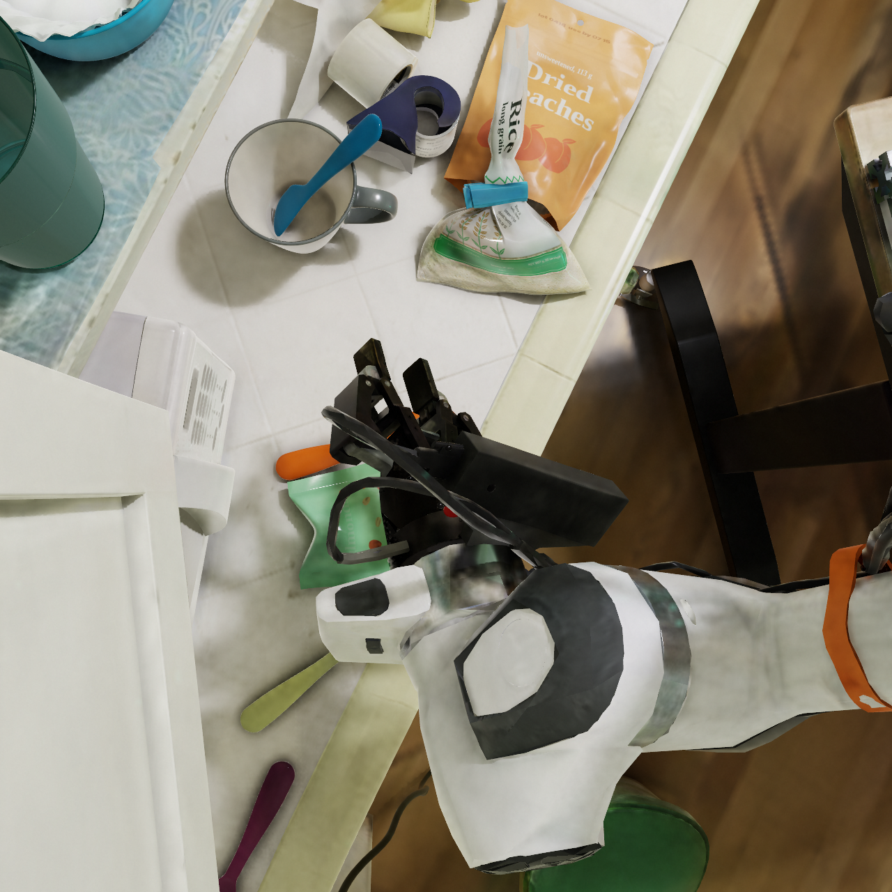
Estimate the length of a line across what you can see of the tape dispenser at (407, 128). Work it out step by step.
True size ≈ 9.3 cm
Edge pixels: (368, 156), (457, 93)
Size in pixels = √((457 − 368)² + (156 − 93)²) = 109 px
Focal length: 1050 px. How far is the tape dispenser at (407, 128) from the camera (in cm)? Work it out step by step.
Depth = focal length × true size / size in pixels = 1050 × 9.3 / 109 = 89.6 cm
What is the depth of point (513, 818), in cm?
52.6
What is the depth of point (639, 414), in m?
1.830
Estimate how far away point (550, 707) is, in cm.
49.6
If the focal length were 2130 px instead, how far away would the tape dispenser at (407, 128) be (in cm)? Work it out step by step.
Depth = focal length × true size / size in pixels = 2130 × 9.3 / 109 = 181.7 cm
